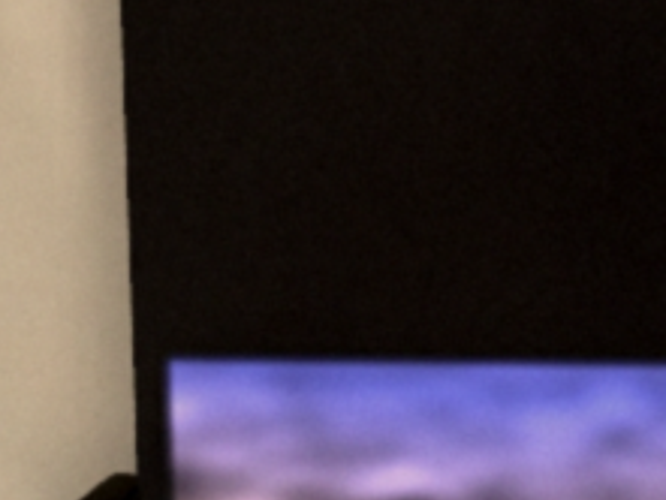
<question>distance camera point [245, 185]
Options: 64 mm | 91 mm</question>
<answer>91 mm</answer>
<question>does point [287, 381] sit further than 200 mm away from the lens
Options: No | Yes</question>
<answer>No</answer>
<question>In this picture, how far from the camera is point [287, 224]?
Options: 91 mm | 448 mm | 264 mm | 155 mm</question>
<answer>91 mm</answer>
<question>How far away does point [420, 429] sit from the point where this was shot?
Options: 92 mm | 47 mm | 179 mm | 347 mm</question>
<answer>92 mm</answer>
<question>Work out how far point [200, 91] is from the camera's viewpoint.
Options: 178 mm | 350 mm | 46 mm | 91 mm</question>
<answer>91 mm</answer>
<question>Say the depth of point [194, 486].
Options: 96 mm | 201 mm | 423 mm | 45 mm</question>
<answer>96 mm</answer>
